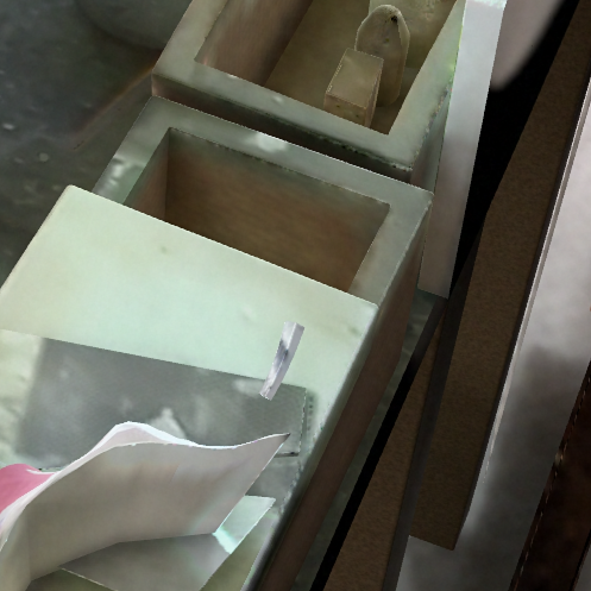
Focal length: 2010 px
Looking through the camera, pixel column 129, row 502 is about 584 mm away.
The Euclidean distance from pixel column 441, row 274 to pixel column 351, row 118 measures 75 mm.
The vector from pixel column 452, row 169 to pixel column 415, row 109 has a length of 28 mm.
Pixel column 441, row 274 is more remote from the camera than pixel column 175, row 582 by 233 mm.
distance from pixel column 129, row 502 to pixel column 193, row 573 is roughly 36 mm
